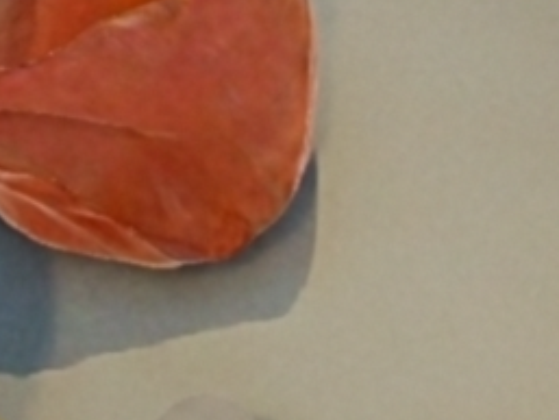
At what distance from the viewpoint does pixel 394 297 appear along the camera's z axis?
2.270 ft

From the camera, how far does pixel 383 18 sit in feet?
2.590

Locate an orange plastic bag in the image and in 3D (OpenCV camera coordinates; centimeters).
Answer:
[125,16], at (-6.4, -8.0, 60.4)

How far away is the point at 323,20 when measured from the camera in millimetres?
797

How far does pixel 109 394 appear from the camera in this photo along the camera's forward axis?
2.268ft

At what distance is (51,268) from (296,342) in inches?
5.51

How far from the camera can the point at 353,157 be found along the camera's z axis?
29.22 inches

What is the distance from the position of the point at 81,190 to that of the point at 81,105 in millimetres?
50

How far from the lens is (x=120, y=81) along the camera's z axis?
2.027 feet

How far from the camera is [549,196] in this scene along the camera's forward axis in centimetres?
70.7

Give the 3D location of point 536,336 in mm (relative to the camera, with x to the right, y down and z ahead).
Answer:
(115, 57, 667)

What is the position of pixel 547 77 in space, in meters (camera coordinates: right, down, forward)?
(0.131, -0.065, 0.747)

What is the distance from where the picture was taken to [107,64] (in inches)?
24.12
